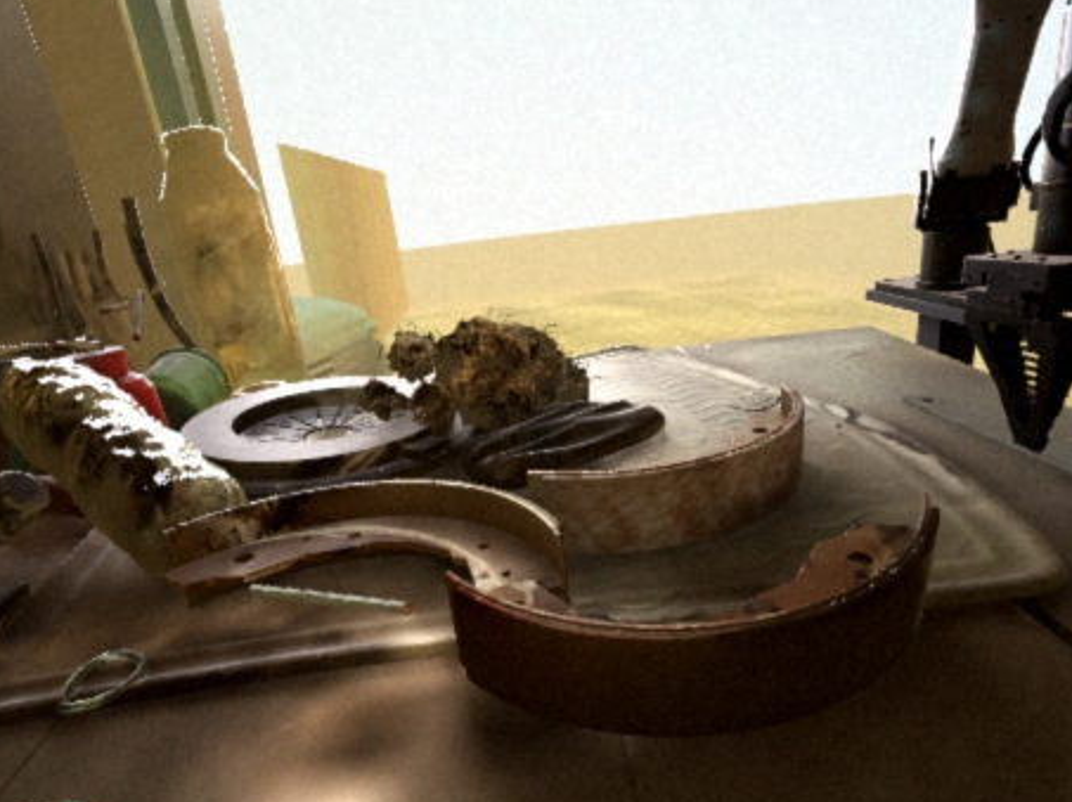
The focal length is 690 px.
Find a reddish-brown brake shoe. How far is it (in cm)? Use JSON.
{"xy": [756, 684], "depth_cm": 21.0}
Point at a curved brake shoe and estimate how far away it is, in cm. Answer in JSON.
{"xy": [323, 535], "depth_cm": 33.4}
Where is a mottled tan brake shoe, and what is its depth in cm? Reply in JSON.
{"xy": [758, 453], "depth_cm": 33.2}
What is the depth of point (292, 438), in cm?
52.2
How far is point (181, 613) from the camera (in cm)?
32.5
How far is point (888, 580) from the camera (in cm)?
21.7
